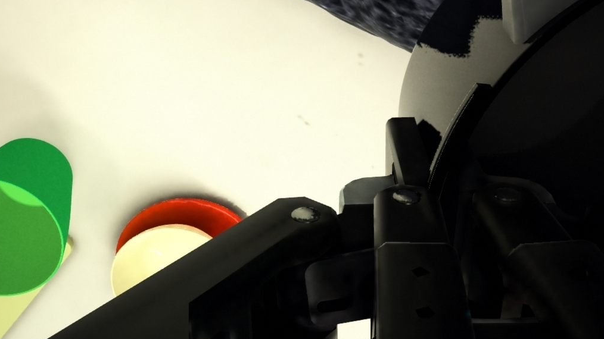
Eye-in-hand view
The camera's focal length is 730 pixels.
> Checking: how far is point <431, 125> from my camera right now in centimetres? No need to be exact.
16 cm
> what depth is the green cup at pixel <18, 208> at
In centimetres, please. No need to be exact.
47 cm
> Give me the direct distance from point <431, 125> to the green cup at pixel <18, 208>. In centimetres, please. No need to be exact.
38 cm
